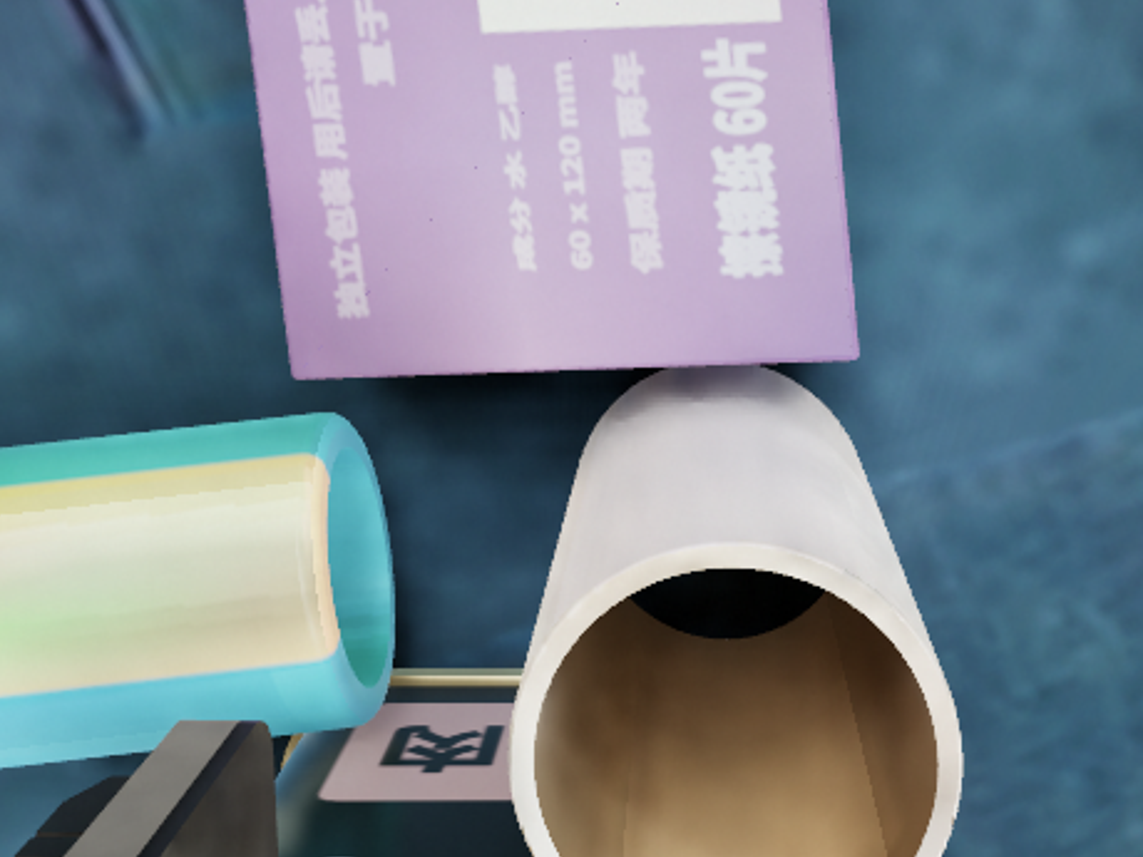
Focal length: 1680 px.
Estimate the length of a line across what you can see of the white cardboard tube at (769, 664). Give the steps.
True size: about 4.1 cm
Endpoints: (524, 664), (939, 664)
Size in the image = 939 - 524 = 415 px
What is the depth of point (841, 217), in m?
0.213
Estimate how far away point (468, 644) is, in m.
0.263
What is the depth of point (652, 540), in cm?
16.7
